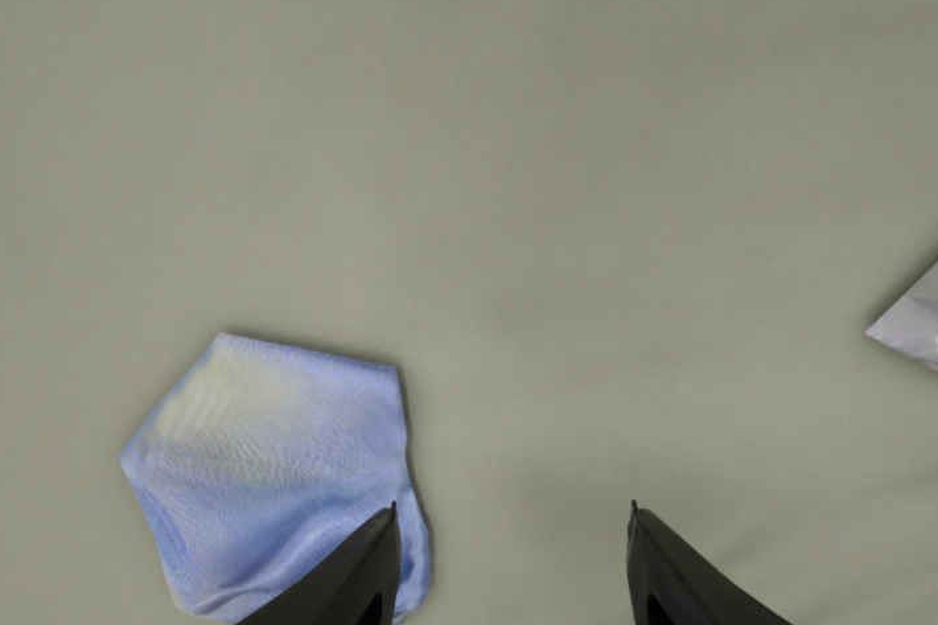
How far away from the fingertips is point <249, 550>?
5.4 inches
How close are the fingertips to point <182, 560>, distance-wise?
6.3 inches
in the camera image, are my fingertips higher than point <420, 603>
yes
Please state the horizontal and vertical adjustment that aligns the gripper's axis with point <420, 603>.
left 1.5 inches, down 4.1 inches
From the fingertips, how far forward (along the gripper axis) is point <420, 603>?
2.5 inches
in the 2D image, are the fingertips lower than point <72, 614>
no
